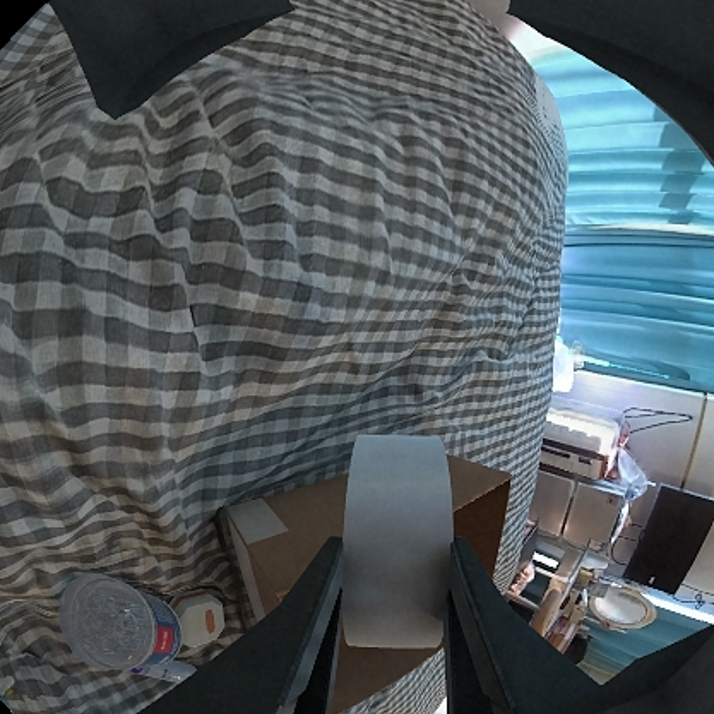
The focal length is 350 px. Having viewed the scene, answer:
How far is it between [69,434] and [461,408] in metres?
0.38

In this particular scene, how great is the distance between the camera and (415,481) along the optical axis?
97 millimetres

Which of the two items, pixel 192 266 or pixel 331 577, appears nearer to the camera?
pixel 331 577

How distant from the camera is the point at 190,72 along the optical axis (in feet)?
0.51

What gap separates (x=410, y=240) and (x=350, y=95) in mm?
132

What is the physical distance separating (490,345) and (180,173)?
1.276 ft

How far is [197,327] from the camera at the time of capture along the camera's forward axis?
0.492 ft

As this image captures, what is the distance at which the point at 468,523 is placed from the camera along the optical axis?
1.027 ft

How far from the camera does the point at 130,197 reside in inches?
4.64

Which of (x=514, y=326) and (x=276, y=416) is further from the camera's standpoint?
(x=514, y=326)

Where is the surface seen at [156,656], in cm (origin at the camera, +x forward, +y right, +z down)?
(14.2, -14.2, 19.8)

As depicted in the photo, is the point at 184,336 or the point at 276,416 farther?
the point at 276,416

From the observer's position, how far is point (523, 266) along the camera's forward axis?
16.62 inches

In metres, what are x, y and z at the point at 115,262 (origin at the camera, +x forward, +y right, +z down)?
(0.116, -0.101, -0.040)

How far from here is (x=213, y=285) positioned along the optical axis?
0.494 ft

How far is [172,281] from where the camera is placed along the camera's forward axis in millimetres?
134

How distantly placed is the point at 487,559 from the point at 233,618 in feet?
0.86

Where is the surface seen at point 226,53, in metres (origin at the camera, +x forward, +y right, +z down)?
(0.179, -0.104, -0.231)

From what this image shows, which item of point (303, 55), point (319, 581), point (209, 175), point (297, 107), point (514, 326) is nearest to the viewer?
point (319, 581)

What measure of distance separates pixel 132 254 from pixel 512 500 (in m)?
0.61

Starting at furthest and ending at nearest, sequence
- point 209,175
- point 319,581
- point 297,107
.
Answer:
point 297,107, point 209,175, point 319,581

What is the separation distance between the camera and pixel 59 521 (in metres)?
0.11

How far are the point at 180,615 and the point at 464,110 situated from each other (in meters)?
0.52
